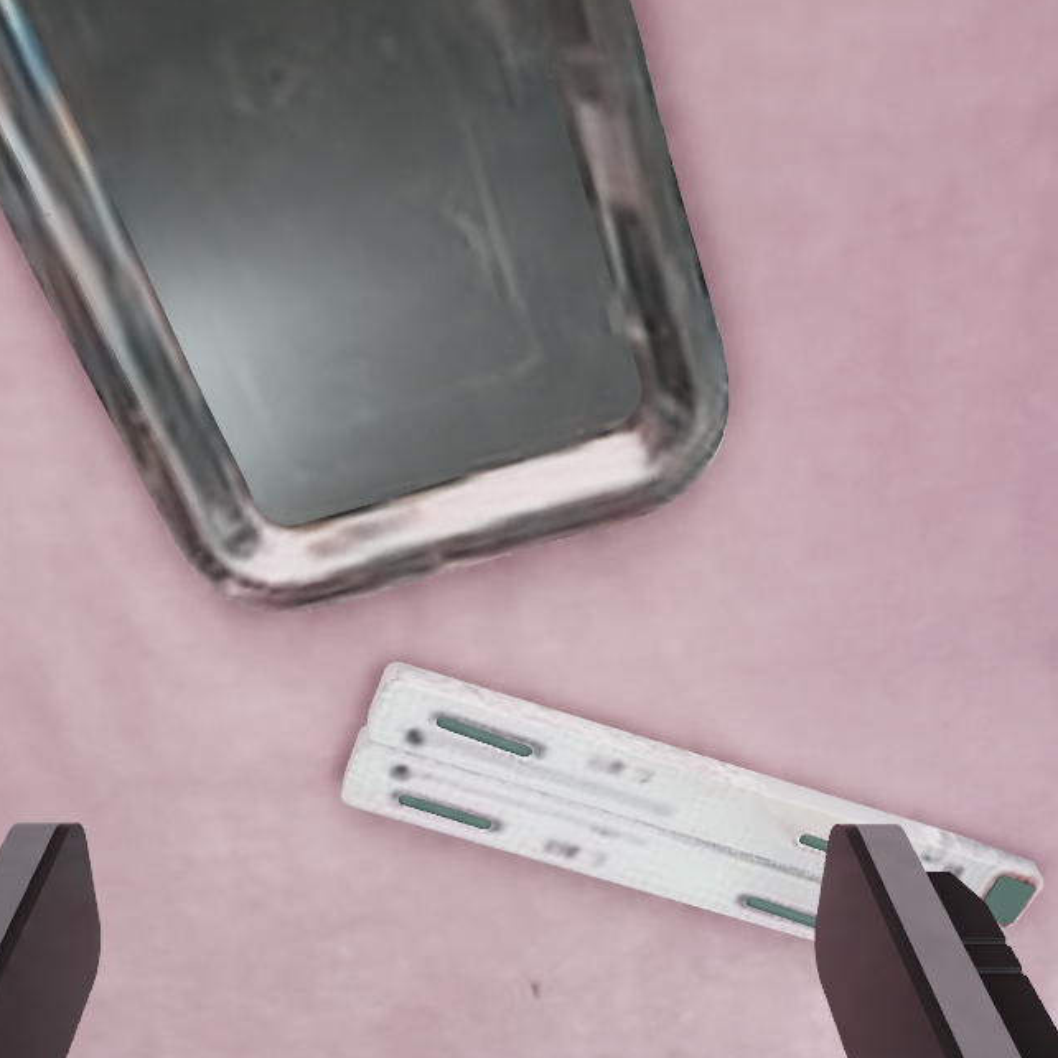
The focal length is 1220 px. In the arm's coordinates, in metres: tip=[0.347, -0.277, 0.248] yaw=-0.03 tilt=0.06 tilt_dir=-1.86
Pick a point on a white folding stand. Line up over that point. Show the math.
White folding stand: at (602, 828)
Where the gripper would land: (475, 262)
Error right in the image ≈ 0.051 m
Error up in the image ≈ -0.218 m
Image right, in the arm's axes = (cos(yaw), sin(yaw)) = (cos(-0.03), sin(-0.03)) = (1.000, -0.030)
Image up, in the arm's axes = (-sin(yaw), cos(yaw)) = (0.030, 1.000)
Move = error right × image right + error up × image up = 0.051 × (1.000, -0.030) + (-0.218) × (0.030, 1.000) = (0.044, -0.220) m
Goal = tip + move = (0.347, -0.277) + (0.044, -0.220) = (0.391, -0.497) m
Length of the move = √(0.044² + (-0.220)²) = 0.224 m
Lined up before moving (within 0.02 m)? 0.224 ≥ 0.02, so no
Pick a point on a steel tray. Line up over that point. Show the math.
Steel tray: at (421, 53)
Where the gripper would land: (475, 262)
Error right in the image ≈ -0.016 m
Error up in the image ≈ 0.060 m
Image right, in the arm's axes = (cos(yaw), sin(yaw)) = (cos(-0.03), sin(-0.03)) = (1.000, -0.030)
Image up, in the arm's axes = (-sin(yaw), cos(yaw)) = (0.030, 1.000)
Move = error right × image right + error up × image up = -0.016 × (1.000, -0.030) + 0.060 × (0.030, 1.000) = (-0.014, 0.060) m
Goal = tip + move = (0.347, -0.277) + (-0.014, 0.060) = (0.333, -0.217) m
Length of the move = √((-0.014)² + 0.060²) = 0.062 m
Lined up before moving (within 0.02 m)? 0.062 ≥ 0.02, so no
